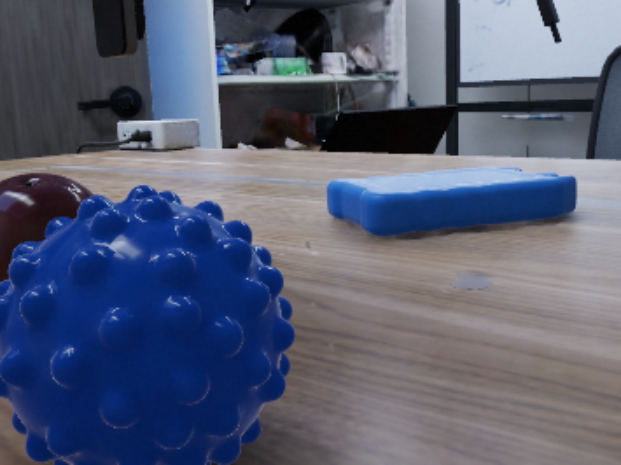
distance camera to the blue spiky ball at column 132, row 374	5.0 in
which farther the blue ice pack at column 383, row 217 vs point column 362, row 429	the blue ice pack at column 383, row 217
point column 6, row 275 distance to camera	10.3 in
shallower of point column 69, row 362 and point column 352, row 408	point column 69, row 362
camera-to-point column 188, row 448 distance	5.3 in
